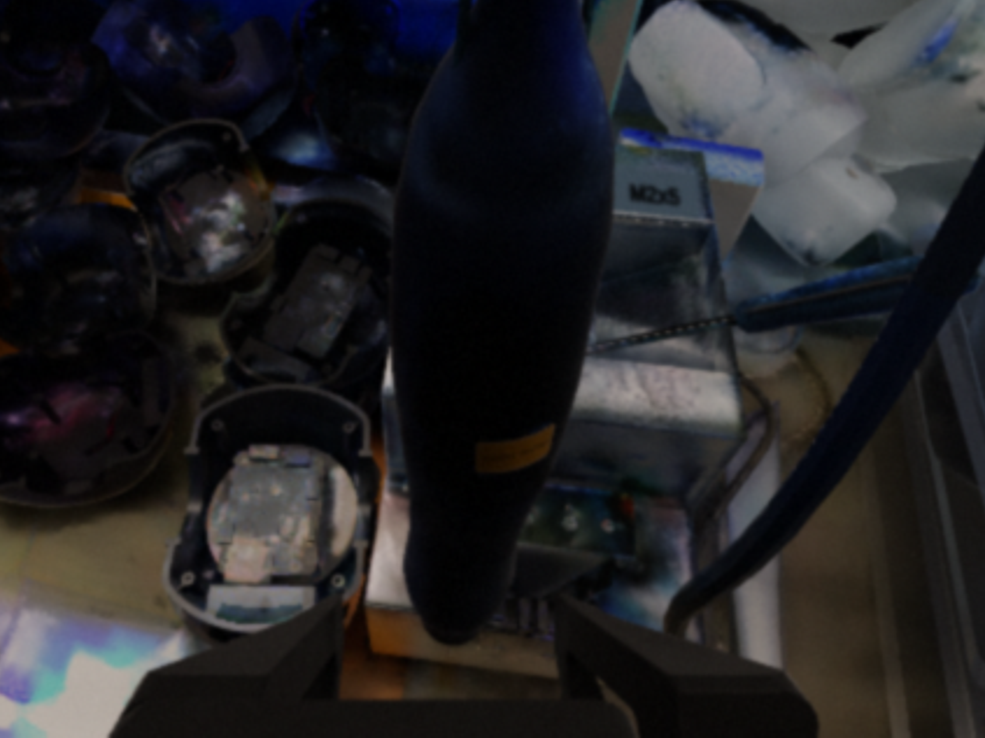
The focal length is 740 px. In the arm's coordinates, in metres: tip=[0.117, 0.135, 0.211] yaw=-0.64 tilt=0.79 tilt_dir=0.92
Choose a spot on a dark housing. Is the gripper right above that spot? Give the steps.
Dark housing: pixel (222, 185)
Going straight down, the gripper lands at: (433, 725)
Error right in the image: about -0.132 m
Error up in the image: about 0.298 m
Image right, in the arm's axes = (cos(yaw), sin(yaw)) = (cos(-0.64), sin(-0.64)) = (0.802, -0.597)
Image up, in the arm's axes = (-sin(yaw), cos(yaw)) = (0.597, 0.802)
Move = error right * image right + error up * image up = -0.132 * (0.802, -0.597) + 0.298 * (0.597, 0.802) = (0.072, 0.318) m
Goal = tip + move = (0.117, 0.135) + (0.072, 0.318) = (0.189, 0.453) m
Length of the move = sqrt(0.072^2 + 0.318^2) = 0.326 m
Lined up (within 0.02 m)? 0.326 >= 0.02, so no
